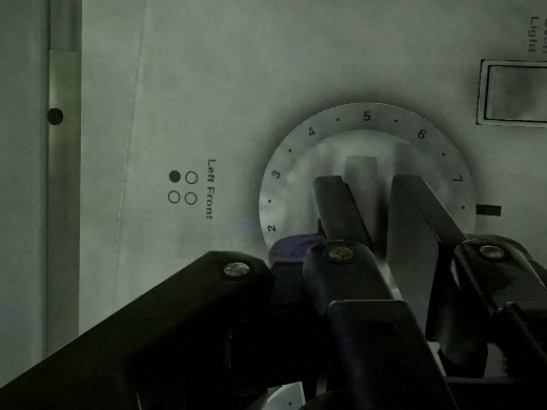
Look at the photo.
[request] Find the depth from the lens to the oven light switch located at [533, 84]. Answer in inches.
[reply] Its depth is about 7.1 in.
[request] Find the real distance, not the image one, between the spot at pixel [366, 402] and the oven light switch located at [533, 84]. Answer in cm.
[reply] I'd say 12.3 cm.
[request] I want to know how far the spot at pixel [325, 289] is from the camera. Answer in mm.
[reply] Somewhere near 114 mm.
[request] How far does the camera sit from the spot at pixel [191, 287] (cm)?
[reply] It's about 11.3 cm away.
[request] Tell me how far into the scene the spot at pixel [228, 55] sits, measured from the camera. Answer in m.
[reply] That's 0.194 m.
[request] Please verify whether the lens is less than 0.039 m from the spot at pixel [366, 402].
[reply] no
